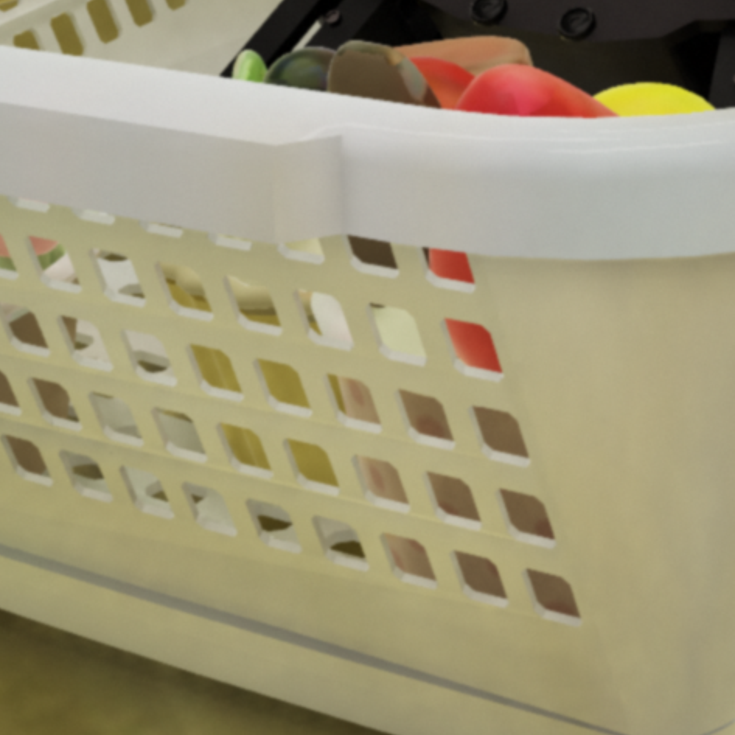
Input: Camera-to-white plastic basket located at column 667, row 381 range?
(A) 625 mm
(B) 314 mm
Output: (B)
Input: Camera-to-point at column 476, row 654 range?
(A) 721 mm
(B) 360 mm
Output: (B)
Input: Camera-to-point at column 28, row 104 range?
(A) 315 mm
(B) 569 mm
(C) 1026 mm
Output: (A)
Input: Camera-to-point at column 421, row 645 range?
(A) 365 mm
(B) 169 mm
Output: (A)
